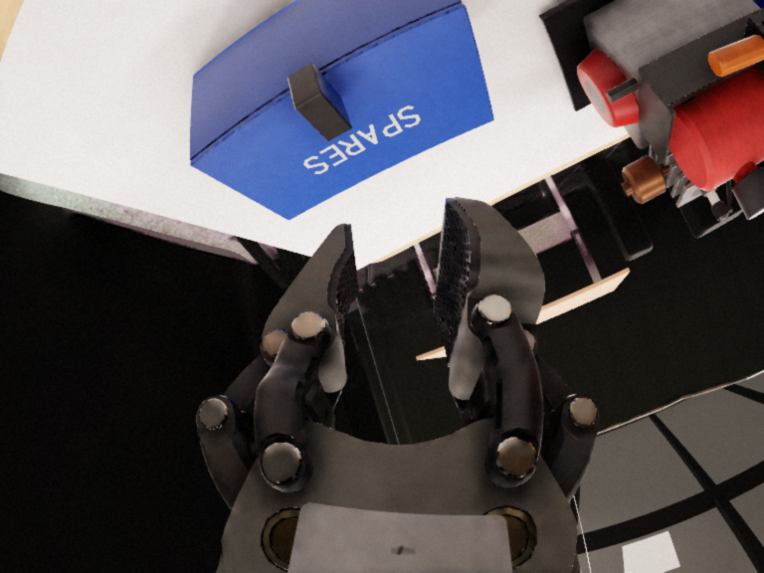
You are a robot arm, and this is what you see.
Left/right offset of the toolbox at (360, 95) with respect to the end effector, in cm? -> 1.5 cm to the left
gripper has to go right for the orange cylinder at (718, 62)? (Y/N) -> Y
Is the fingertip distance to the point at (231, 222) shorter than 60 cm? (Y/N) -> Y
If we only count the gripper's forward direction, how far is the orange cylinder at (718, 62) from the fingertips, in cm? -> 6.7 cm
How much farther forward along the tool axis is the point at (249, 215) than the fingertips, in cm? -> 16.4 cm
